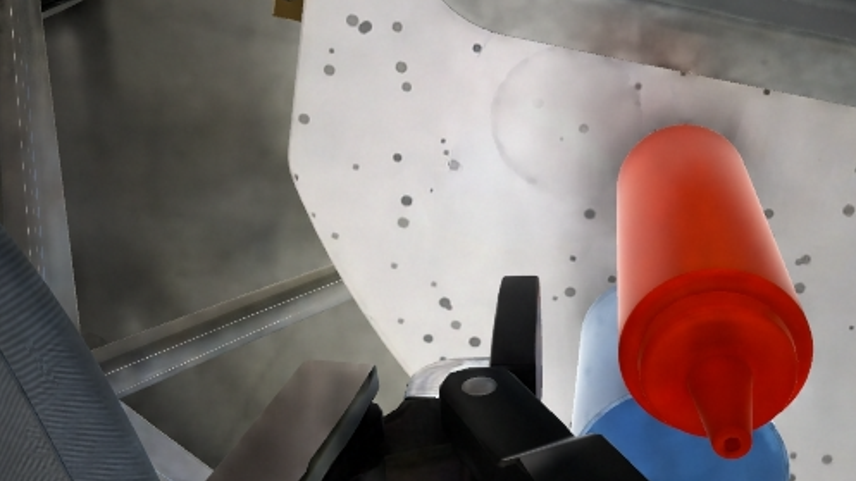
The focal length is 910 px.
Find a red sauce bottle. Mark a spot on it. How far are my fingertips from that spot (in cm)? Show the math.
Where the fingertips would meet: pixel (709, 297), depth ~ 16.9 cm
Red sauce bottle: pixel (701, 338), depth ~ 15.6 cm
Ahead = object depth - fingertip depth = 15.6 - 16.9 = -1.3 cm
Right of the fingertips ~ -0.4 cm
Down from the fingertips ~ 0.6 cm
Total distance = sqrt(ahead**2 + right**2 + down**2) = sqrt((-1.3)**2 + (-0.4)**2 + 0.6**2) = 1.5 cm
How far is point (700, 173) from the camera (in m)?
0.202
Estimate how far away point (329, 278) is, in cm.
73.5
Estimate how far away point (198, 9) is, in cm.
78.4
